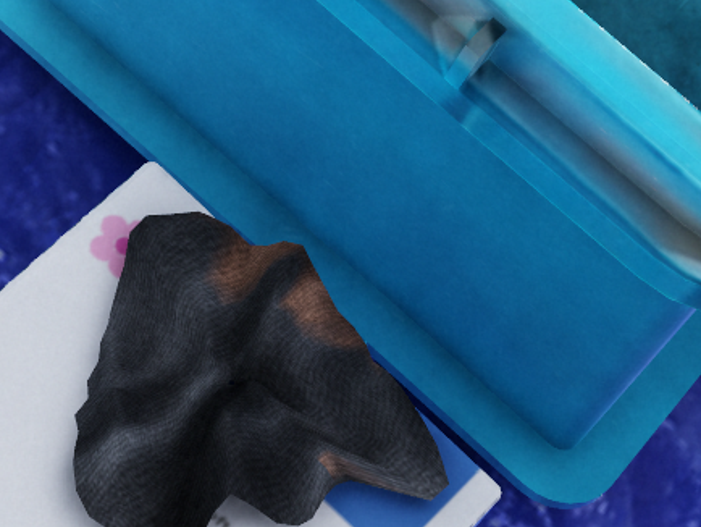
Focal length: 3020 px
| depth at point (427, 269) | 0.884 m |
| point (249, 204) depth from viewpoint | 0.920 m |
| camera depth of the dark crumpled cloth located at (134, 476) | 0.776 m |
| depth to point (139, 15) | 0.893 m |
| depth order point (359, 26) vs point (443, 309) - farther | point (443, 309) |
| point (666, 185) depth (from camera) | 0.737 m |
